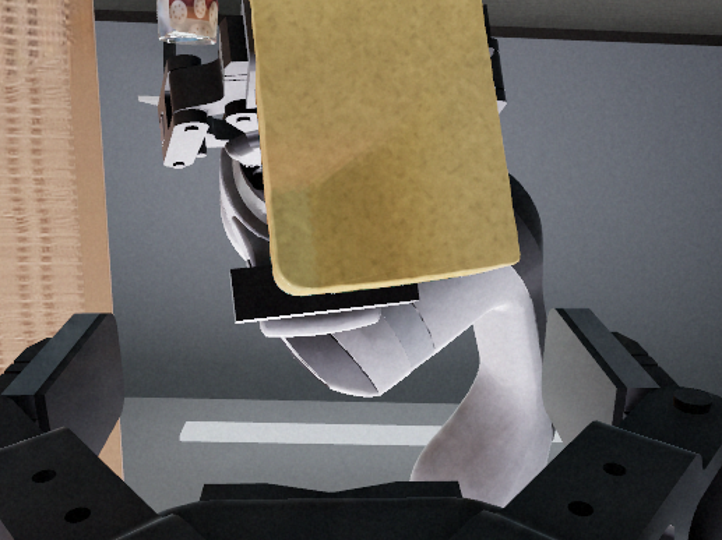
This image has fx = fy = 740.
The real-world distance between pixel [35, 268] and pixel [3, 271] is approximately 3.8 cm.
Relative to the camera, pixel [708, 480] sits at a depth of 9.3 cm.
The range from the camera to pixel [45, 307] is 93.5 cm.
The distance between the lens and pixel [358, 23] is 21.3 cm.
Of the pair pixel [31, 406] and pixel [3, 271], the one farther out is pixel [3, 271].
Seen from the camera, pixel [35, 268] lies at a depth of 92.4 cm.
